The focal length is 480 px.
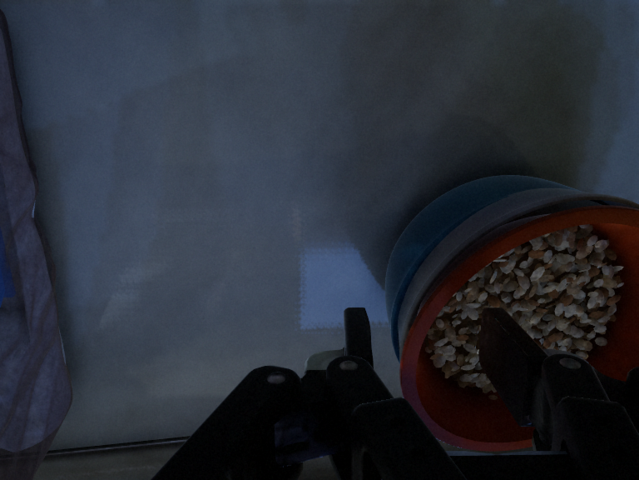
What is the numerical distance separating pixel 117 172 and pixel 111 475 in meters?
0.194

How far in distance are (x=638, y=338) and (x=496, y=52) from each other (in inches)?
5.31

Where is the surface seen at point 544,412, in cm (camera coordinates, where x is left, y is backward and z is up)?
(-5.9, -12.4, -4.5)

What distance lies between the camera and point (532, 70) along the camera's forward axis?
206 millimetres

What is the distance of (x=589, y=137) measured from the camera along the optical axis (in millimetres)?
224

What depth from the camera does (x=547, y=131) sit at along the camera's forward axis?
0.720 ft

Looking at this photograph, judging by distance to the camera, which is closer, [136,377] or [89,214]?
[89,214]

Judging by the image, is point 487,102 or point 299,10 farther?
point 487,102

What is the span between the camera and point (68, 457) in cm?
28.5

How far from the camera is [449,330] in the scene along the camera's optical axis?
20.0cm

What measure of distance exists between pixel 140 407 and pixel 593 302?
0.777 ft

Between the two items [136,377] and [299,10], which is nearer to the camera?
[299,10]

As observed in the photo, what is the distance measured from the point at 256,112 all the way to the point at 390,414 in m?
0.143

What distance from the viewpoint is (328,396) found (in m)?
0.119

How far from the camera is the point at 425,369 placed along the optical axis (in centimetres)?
20.9

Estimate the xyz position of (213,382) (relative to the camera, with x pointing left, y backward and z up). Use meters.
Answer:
(0.059, -0.265, -0.079)

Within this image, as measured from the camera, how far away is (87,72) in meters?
0.187

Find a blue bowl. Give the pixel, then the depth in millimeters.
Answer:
[475,195], 195 millimeters
